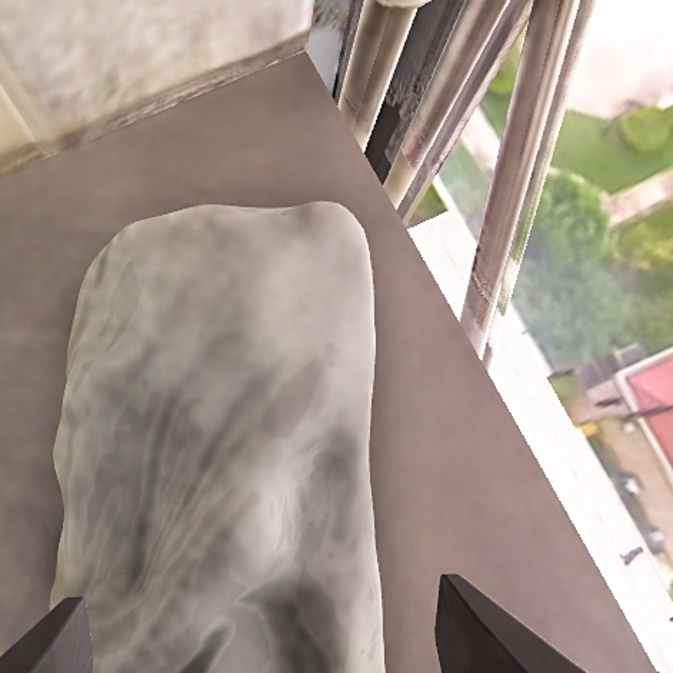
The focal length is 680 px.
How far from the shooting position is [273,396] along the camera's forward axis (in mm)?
165

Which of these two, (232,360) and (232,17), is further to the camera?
(232,17)

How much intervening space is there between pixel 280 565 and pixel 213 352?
0.05 metres

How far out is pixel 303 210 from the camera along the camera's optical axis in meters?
0.18

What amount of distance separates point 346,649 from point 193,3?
0.21 metres

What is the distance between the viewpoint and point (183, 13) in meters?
0.24

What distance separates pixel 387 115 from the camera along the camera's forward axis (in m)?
0.64

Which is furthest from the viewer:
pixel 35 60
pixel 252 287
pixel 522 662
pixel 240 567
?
pixel 35 60

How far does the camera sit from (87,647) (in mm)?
107

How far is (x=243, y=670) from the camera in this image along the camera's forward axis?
0.505ft

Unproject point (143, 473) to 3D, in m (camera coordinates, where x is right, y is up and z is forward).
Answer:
(-0.047, -0.033, 0.159)

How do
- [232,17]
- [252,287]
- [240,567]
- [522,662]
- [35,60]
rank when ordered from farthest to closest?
[232,17] → [35,60] → [252,287] → [240,567] → [522,662]

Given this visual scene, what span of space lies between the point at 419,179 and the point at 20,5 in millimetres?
614

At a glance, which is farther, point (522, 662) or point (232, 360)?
point (232, 360)

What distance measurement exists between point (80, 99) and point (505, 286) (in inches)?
12.54

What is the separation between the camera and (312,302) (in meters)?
0.18

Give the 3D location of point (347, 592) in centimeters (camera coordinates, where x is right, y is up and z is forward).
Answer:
(0.2, -6.3, 16.8)

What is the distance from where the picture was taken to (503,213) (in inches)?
15.05

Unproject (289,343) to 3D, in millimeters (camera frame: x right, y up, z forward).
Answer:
(-12, -2, 170)

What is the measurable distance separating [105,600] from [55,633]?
0.07 metres

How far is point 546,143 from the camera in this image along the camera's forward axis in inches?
14.93

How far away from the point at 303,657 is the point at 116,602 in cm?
4.7

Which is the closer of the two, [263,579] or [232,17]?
[263,579]
